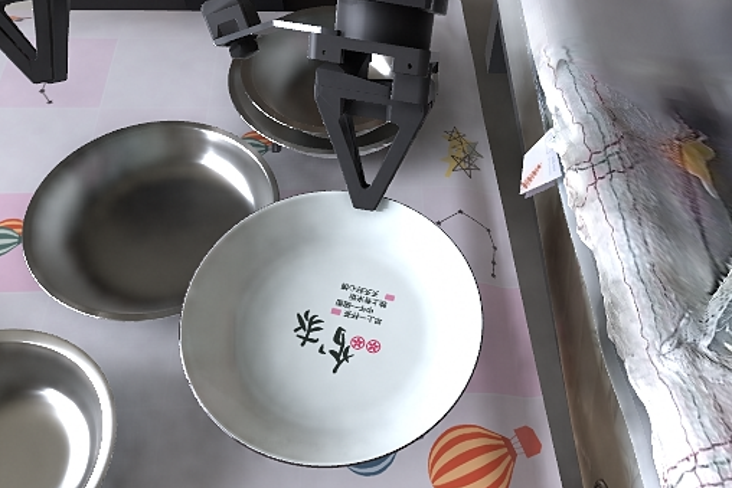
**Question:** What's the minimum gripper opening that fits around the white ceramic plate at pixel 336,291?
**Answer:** 17.8 cm

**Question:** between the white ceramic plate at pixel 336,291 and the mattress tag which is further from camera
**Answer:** the mattress tag

